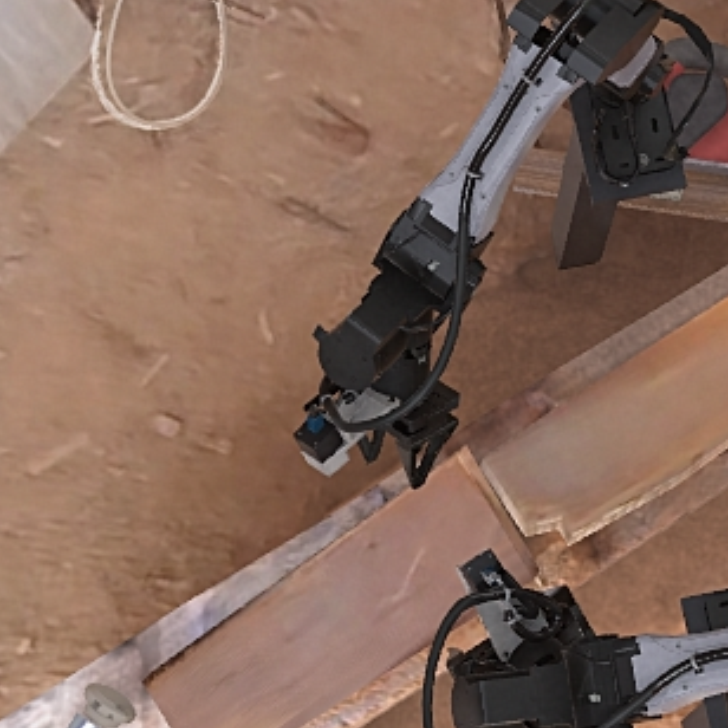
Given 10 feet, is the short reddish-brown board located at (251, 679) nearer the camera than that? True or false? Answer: True
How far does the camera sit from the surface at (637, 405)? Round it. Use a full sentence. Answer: The range from the camera to the surface at (637, 405) is 8 feet.
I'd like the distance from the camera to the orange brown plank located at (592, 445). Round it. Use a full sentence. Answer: The camera depth at the orange brown plank located at (592, 445) is 8 feet.
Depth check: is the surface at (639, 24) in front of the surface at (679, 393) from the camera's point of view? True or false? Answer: True
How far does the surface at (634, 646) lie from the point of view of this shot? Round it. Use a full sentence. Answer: The camera sees the surface at (634, 646) at a depth of 7 feet.
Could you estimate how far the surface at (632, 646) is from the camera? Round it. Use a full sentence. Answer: The distance between the lens and the surface at (632, 646) is 7 feet.
